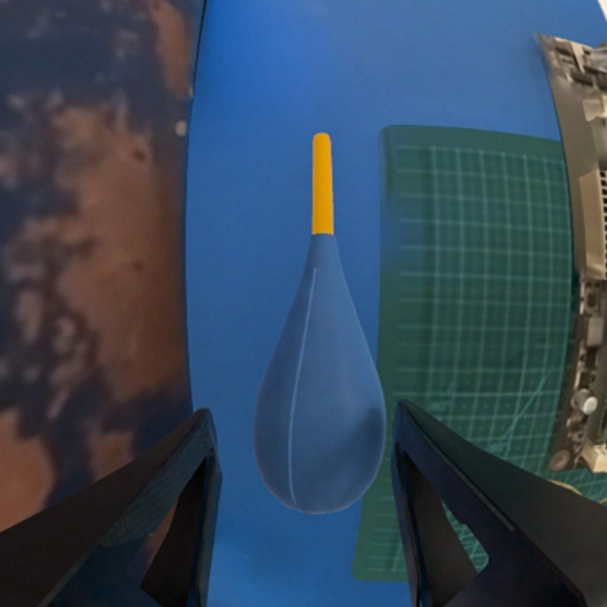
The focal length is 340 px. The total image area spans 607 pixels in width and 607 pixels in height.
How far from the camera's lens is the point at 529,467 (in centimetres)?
12.0

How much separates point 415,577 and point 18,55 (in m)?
0.153

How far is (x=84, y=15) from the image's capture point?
0.057 m

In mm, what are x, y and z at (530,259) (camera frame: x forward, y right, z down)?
(115, 90, -17)

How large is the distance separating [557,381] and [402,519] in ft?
0.305

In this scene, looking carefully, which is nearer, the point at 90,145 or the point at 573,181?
the point at 90,145

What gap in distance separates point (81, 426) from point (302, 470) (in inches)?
2.50

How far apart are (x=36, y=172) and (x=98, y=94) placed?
34 mm

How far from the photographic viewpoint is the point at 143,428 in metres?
0.105

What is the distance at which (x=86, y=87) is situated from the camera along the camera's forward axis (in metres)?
0.067

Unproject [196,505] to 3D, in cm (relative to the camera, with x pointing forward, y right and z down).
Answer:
(7.7, -2.8, 5.4)

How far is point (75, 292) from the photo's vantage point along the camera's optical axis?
7.5 centimetres

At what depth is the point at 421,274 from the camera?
0.407 ft

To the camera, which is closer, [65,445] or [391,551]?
[65,445]

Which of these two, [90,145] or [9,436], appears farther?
[90,145]

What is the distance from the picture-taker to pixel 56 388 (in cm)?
6.7

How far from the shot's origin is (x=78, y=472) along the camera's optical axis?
0.071 m
